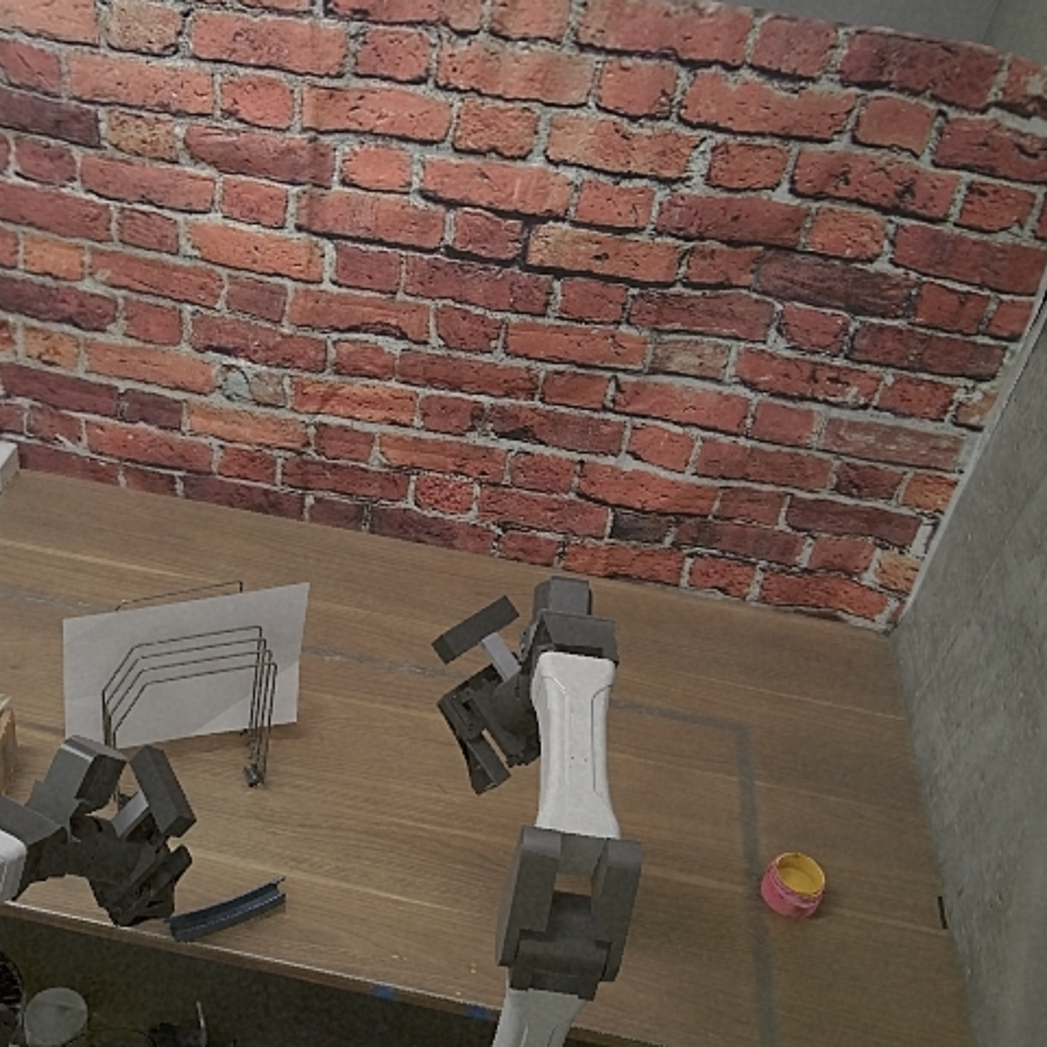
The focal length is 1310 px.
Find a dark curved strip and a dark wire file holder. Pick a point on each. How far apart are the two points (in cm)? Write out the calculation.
Dark curved strip: at (208, 917), depth ≈ 141.9 cm
Dark wire file holder: at (254, 777), depth ≈ 155.9 cm
Gap in the image plane ≈ 12.9 cm
Depth gap = 155.9 − 141.9 = 14.0 cm
Straight-line distance = √(gap in the image plane² + depth gap²) = √(12.9² + 14.0²) = 19.0 cm
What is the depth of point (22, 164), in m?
1.705
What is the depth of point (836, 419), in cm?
172.8
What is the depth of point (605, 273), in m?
1.655
